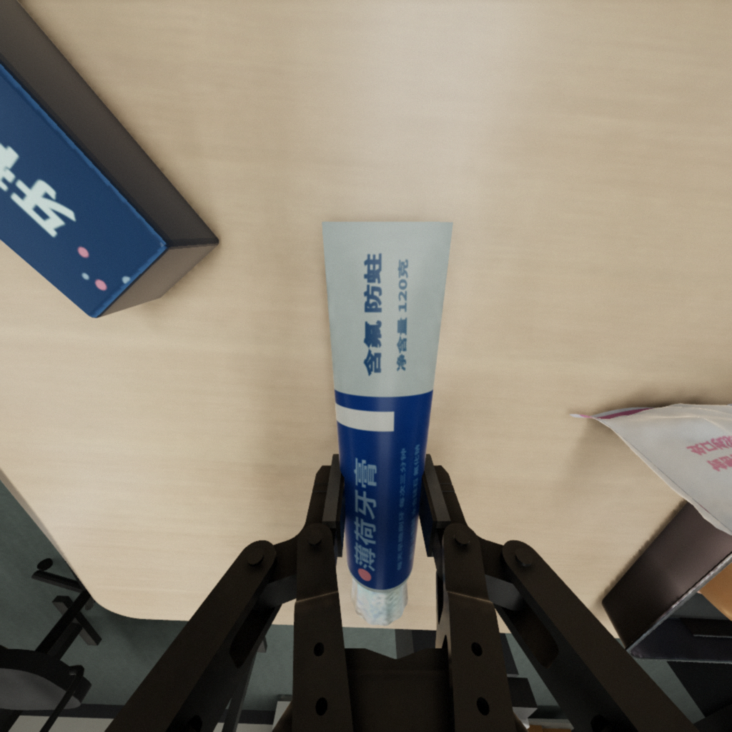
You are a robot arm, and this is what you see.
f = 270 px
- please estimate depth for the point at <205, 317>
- Roughly 154mm
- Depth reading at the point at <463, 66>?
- Roughly 108mm
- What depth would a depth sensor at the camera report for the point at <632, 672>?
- Roughly 66mm
